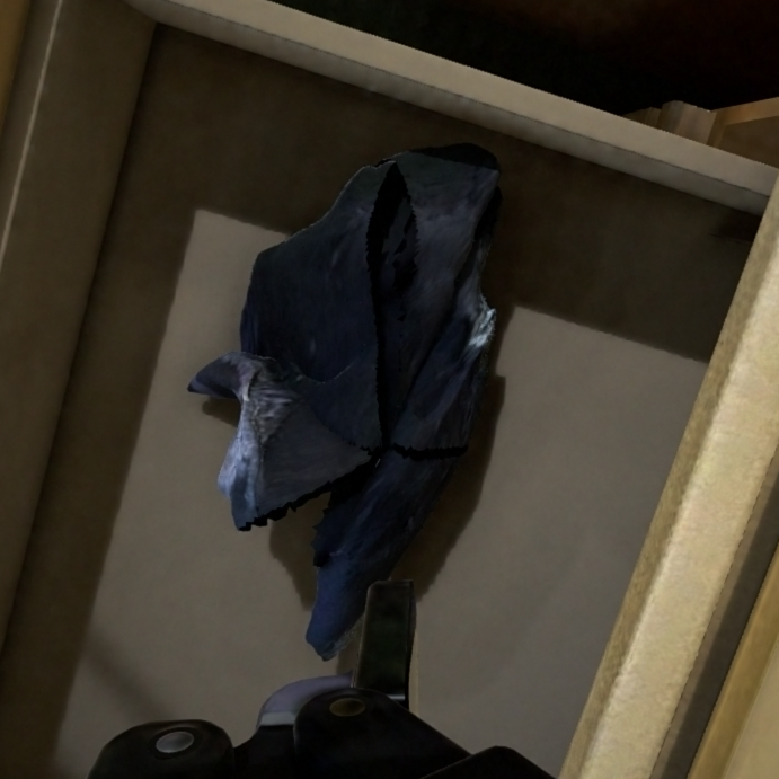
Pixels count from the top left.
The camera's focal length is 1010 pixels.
What is the remaining forward travel for the fingers to reach the crumpled dark cloth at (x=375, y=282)?
158 millimeters
Is the gripper pointing at point (x=479, y=263) tightly enough, meaning within 30 millimeters? Return a boolean.
false
Q: lateral offset of the crumpled dark cloth from the end effector's fingertips.
56 millimeters to the left
Point (x=511, y=88) — depth?
280 millimeters
the depth at point (x=479, y=263)?
322 millimeters
